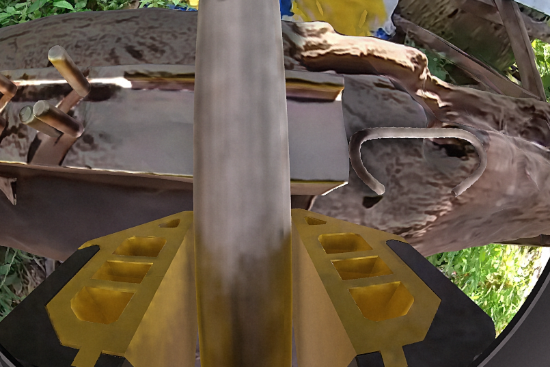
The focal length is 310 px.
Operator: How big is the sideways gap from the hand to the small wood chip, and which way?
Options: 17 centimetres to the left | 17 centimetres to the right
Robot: 17 centimetres to the left
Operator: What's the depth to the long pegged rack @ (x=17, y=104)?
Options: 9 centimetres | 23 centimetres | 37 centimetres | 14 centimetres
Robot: 14 centimetres
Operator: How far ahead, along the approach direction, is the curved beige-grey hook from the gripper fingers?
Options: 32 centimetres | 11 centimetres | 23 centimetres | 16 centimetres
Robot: 11 centimetres
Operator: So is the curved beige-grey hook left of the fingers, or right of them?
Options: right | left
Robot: right
